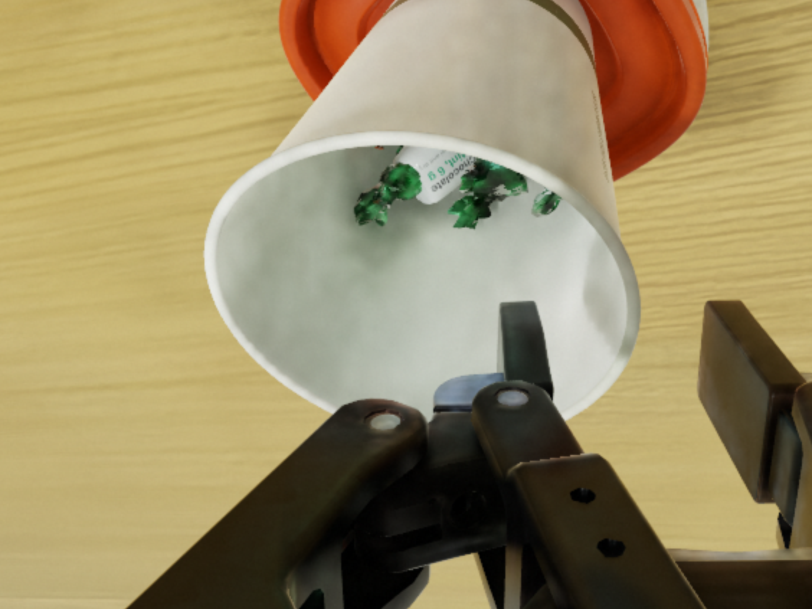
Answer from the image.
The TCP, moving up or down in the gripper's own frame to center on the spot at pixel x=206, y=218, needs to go 5.2 centimetres down.
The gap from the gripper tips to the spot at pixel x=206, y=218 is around 30.4 centimetres.
